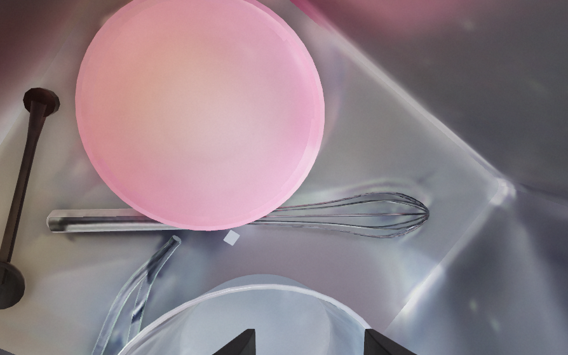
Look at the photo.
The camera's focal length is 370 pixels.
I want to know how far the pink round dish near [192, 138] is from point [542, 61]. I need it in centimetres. 26.5 centimetres
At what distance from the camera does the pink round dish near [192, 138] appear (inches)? 13.4 inches
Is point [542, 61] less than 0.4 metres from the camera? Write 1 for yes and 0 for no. 1
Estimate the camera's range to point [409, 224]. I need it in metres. 0.397 metres
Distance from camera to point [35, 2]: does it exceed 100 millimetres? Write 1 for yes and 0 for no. 1
